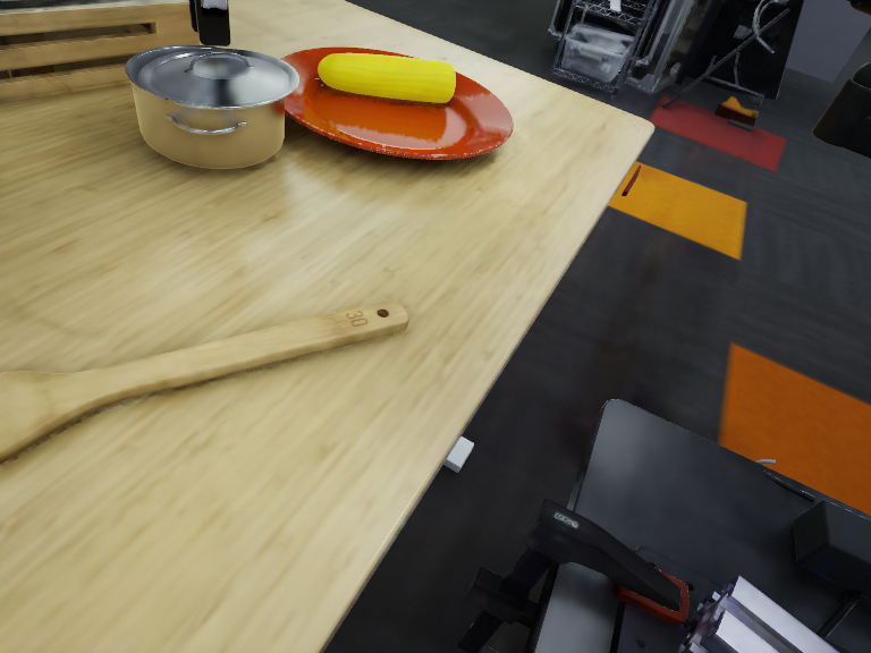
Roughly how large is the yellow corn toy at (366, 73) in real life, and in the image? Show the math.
Real size ≈ 14.8 cm
Opposite edges: (317, 68), (455, 84)
Size in the image = sqrt((455 - 317)^2 + (84 - 68)^2) = 139 px
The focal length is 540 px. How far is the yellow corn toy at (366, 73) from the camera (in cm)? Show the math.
Distance from the camera = focal length * real size / size in the image = 540 * 14.8 / 139 = 57.5 cm
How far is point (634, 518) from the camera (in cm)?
39.2
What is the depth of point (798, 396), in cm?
165.6
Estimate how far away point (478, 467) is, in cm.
125.5
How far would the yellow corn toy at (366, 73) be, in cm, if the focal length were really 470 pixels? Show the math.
Distance from the camera = focal length * real size / size in the image = 470 * 14.8 / 139 = 50.0 cm
